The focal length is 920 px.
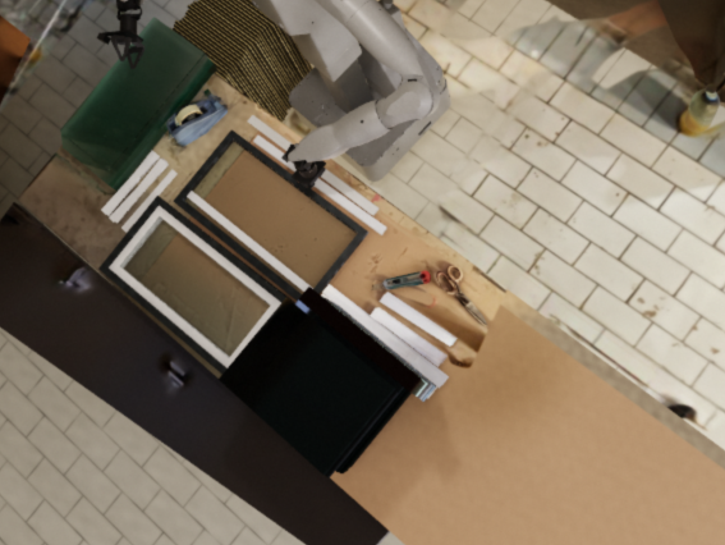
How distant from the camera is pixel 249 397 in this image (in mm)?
2610

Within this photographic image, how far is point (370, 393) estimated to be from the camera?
8.360 ft

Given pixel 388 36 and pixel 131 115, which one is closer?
pixel 388 36

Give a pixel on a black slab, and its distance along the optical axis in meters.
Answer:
[335, 319], 2.581 meters

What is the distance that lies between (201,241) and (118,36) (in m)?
0.727

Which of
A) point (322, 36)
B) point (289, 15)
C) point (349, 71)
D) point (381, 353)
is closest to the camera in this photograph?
point (381, 353)

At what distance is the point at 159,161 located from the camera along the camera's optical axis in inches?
124.99

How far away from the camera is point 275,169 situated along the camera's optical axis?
10.092ft

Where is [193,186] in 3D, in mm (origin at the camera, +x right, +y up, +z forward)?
(-576, 294, 3124)

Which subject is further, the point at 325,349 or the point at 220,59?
the point at 220,59

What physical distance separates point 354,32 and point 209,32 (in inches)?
47.34

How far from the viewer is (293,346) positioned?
2620 mm

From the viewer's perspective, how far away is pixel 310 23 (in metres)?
2.936

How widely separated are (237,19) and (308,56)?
1.468 feet

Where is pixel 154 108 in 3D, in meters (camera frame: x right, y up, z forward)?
(-0.725, 0.571, 3.175)

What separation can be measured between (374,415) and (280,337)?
1.139 feet

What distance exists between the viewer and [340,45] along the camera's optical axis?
3.181 meters

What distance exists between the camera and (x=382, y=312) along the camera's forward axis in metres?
2.901
